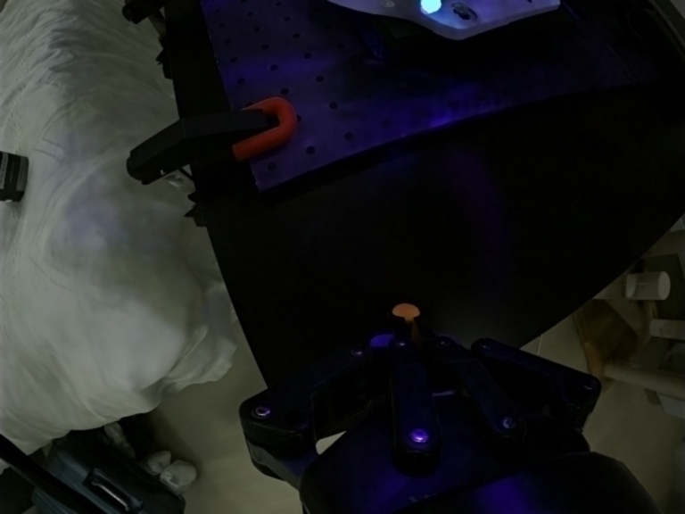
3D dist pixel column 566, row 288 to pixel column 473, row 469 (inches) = 7.0
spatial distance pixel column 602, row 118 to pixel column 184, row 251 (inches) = 19.4
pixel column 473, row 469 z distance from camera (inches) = 2.3
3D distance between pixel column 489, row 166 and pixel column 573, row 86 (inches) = 5.2
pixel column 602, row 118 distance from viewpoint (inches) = 7.5
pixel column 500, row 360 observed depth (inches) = 4.1
